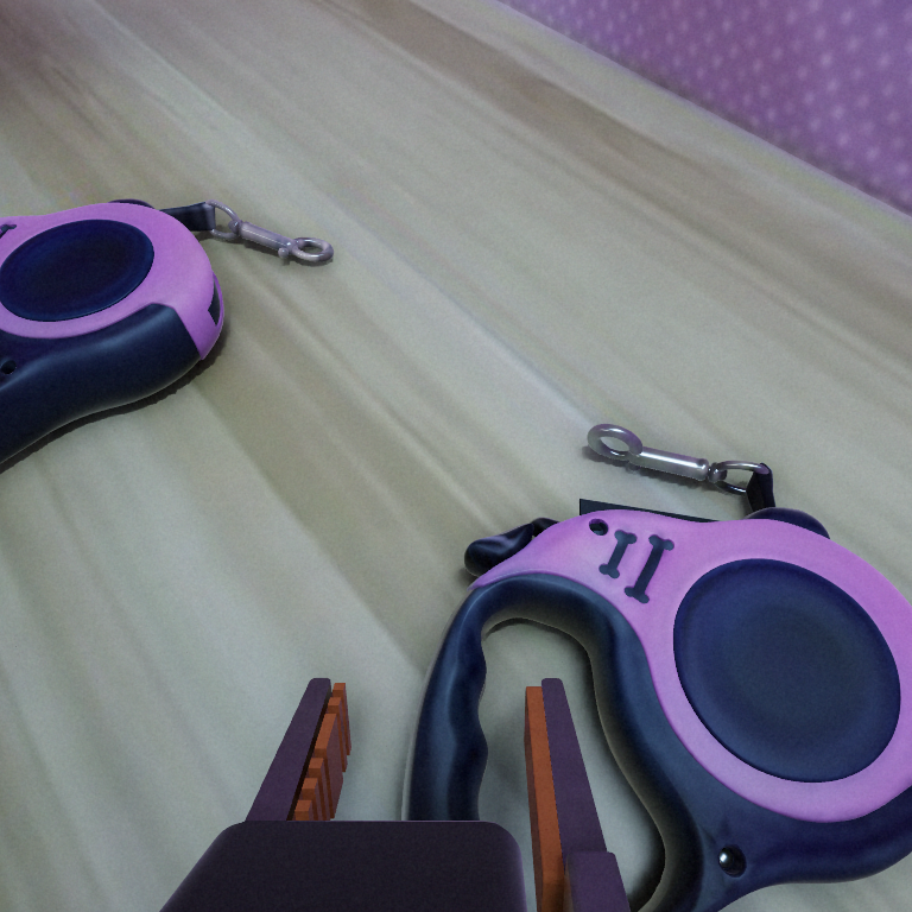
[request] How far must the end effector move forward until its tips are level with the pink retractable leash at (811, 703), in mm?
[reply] 9 mm
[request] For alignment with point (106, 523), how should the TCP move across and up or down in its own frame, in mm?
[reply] left: 103 mm, up: 4 mm
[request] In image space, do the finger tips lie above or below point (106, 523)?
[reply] below
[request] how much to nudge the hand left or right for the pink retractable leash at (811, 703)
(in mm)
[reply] right: 78 mm
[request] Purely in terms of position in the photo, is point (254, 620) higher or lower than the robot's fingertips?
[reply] higher
